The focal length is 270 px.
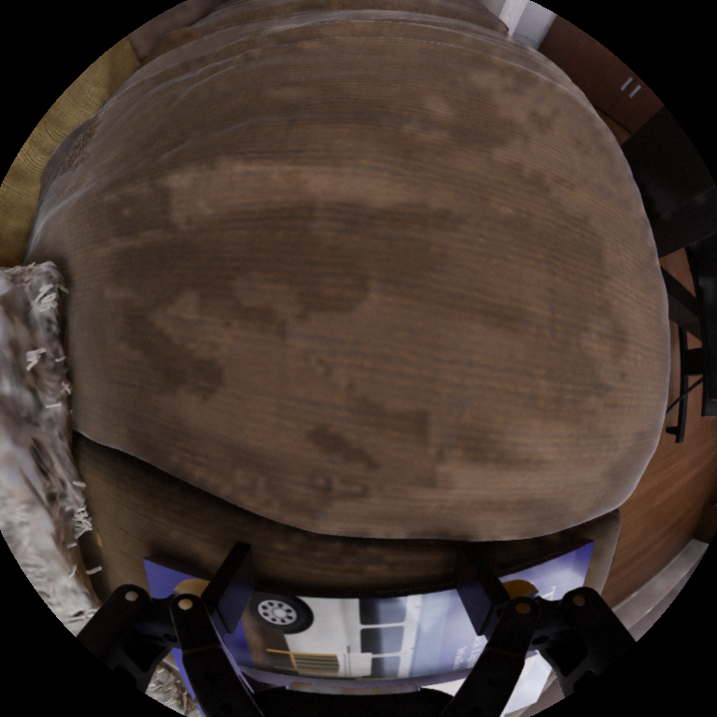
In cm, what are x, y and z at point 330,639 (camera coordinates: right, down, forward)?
(-1.2, 12.3, 7.5)

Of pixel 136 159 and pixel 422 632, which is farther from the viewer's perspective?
pixel 136 159

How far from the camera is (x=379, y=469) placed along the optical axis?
89 millimetres

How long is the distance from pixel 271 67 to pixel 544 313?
8.07 inches

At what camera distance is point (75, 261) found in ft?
0.32

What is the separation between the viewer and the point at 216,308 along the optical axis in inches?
3.51

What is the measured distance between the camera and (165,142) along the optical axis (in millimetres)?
98

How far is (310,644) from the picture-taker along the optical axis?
7.3 cm

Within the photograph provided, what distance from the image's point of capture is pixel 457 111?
8.9 centimetres

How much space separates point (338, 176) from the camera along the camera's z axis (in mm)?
87

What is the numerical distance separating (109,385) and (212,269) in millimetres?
81

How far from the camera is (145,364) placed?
0.09m

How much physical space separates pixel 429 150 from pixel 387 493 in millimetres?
132

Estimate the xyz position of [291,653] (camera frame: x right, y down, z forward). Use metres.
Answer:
(-0.031, 0.137, 0.071)

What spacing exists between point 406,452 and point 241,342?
68mm
